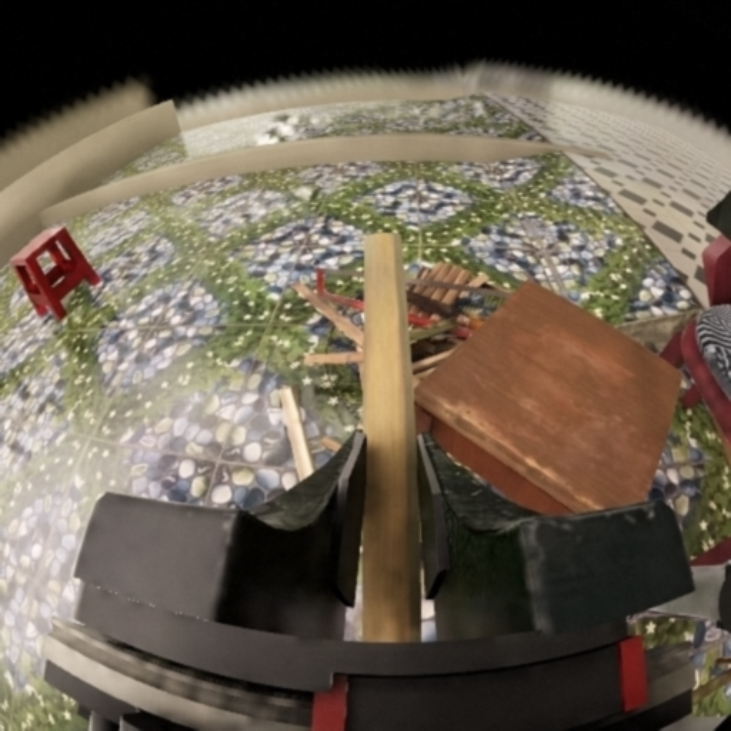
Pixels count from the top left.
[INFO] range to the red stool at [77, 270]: 45 inches.
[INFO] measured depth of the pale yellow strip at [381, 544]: 5 inches.
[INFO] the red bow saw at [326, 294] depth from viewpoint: 35 inches.
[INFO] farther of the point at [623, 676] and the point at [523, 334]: The point at [523, 334].
